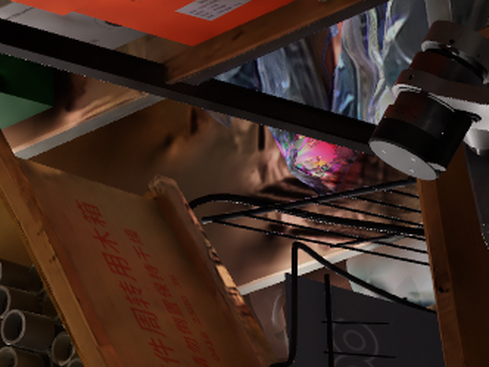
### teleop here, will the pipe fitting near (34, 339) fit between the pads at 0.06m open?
yes

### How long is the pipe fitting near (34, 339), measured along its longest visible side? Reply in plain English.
close to 0.05m

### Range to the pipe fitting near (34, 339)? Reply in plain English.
The camera is 2.84m from the pipe fitting near (34, 339).

